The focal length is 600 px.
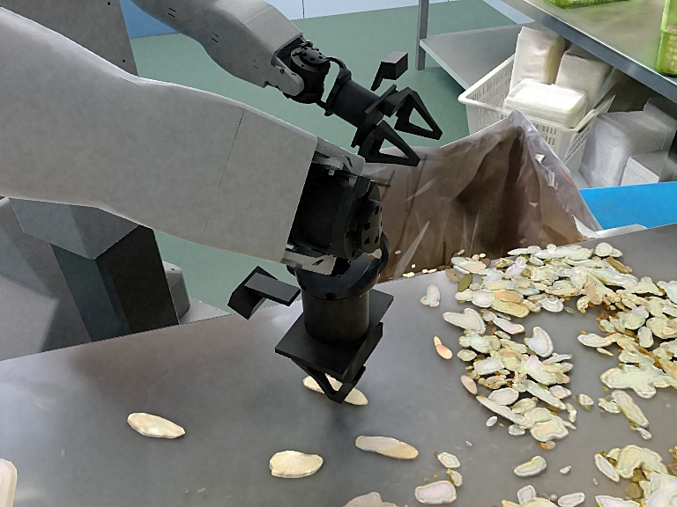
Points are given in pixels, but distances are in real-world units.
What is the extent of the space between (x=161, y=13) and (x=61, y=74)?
0.66 meters

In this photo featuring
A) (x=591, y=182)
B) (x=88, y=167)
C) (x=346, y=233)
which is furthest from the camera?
(x=591, y=182)

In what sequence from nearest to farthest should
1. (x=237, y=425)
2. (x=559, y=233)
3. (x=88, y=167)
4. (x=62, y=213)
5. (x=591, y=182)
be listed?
(x=88, y=167) → (x=237, y=425) → (x=62, y=213) → (x=559, y=233) → (x=591, y=182)

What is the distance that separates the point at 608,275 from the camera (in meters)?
0.71

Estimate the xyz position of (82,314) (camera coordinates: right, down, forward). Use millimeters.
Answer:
(-453, 108, 1068)

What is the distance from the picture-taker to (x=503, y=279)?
72.2 centimetres

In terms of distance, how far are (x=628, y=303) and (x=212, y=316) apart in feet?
3.17

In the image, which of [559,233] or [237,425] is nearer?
[237,425]

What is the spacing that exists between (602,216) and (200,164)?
101.2 cm

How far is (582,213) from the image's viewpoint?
1.00m

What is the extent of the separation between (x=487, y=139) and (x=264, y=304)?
894mm

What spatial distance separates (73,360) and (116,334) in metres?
0.41

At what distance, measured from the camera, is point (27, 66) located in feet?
1.02

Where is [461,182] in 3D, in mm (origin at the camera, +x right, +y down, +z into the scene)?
(236, -136, 1163)

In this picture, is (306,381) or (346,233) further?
(306,381)

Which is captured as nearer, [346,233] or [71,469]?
[346,233]

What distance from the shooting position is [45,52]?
0.32 meters

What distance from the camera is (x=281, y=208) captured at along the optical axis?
0.40 meters

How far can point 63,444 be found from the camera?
1.864 feet

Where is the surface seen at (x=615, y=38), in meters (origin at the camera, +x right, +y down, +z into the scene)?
(0.747, -0.580, 1.628)

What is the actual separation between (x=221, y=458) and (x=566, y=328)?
38.9cm

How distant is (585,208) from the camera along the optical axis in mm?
1017

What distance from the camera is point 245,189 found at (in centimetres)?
37.8
